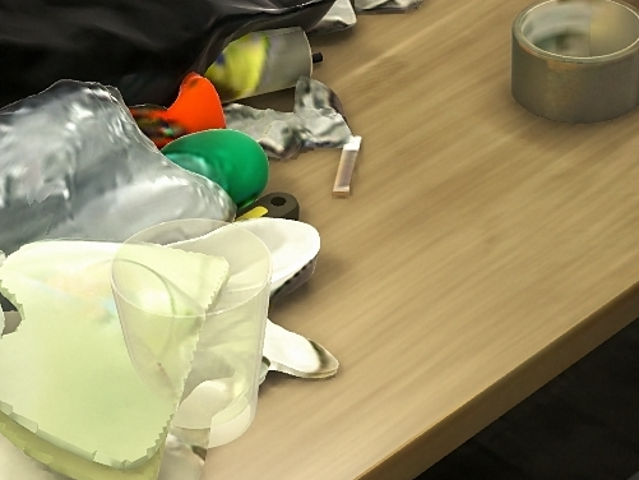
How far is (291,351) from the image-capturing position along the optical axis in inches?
60.29

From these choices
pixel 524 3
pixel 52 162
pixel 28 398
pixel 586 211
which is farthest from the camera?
pixel 524 3

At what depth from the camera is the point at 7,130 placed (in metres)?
1.56

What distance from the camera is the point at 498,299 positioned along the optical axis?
5.196 ft

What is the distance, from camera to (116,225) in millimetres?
1575

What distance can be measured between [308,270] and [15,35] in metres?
0.25

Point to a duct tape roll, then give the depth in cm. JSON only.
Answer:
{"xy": [554, 77], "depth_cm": 171.4}

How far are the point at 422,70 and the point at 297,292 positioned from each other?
0.26m

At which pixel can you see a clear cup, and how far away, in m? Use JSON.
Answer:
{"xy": [226, 365], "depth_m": 1.438}

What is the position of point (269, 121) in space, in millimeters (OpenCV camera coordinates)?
(-32, -76, 1712)

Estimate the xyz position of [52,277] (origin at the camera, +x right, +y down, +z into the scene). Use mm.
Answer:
(-149, 21, 1486)

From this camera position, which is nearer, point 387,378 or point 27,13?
point 387,378

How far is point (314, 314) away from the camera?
1.58 metres

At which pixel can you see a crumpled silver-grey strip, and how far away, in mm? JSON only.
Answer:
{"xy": [305, 121], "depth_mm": 1719}

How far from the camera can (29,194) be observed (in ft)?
5.11

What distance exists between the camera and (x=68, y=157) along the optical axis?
155.3 cm

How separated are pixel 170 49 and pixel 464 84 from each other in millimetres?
212

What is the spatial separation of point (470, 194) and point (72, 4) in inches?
11.12

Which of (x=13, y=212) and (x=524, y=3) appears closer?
(x=13, y=212)

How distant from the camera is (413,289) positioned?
5.228 feet
